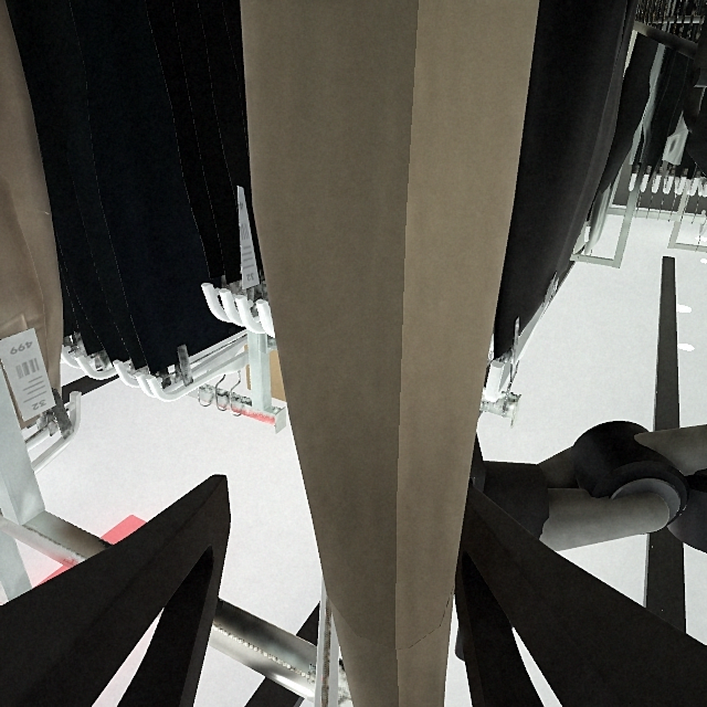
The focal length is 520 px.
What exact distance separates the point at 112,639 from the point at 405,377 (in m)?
0.049

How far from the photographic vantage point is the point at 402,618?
0.060 m

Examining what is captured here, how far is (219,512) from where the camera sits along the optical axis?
0.344 ft

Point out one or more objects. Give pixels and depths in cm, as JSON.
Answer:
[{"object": "beige trousers", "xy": [403, 90], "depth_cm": 3.2}]

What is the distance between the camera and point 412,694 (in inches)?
2.70

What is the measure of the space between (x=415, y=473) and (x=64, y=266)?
30.38 inches

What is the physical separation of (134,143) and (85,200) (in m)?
0.112

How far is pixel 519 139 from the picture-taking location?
41mm

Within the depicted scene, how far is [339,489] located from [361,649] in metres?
0.028

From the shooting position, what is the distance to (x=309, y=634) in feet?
5.924

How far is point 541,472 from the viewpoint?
0.345 meters

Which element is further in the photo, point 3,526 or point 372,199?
point 3,526

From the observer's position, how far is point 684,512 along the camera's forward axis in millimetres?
329

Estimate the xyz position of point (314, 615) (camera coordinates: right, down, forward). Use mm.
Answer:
(-141, 942, 1872)

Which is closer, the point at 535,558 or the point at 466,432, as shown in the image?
the point at 466,432

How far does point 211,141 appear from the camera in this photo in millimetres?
540

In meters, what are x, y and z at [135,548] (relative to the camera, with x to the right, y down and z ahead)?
(-0.031, 0.028, 0.075)

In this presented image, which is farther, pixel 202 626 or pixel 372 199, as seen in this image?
pixel 202 626
